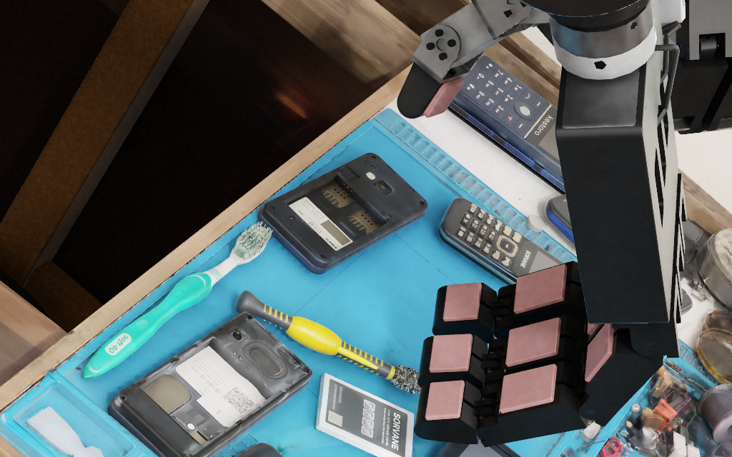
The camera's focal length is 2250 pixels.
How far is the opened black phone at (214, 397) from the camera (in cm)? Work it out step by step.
True size ≈ 5.2 cm
Edges: (180, 352), (242, 434)
Size in pixels = √((242 - 180)² + (434 - 352)²) = 103 px
Depth = focal length × true size / size in pixels = 2250 × 5.2 / 103 = 113.6 cm
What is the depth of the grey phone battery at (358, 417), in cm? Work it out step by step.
True size ≈ 5.6 cm
Edges: (318, 399), (412, 442)
Size in pixels = √((412 - 318)² + (442 - 399)²) = 103 px
Depth = focal length × true size / size in pixels = 2250 × 5.6 / 103 = 122.3 cm
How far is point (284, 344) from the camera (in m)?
1.199
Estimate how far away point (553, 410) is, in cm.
111.7
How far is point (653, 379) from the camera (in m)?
1.350
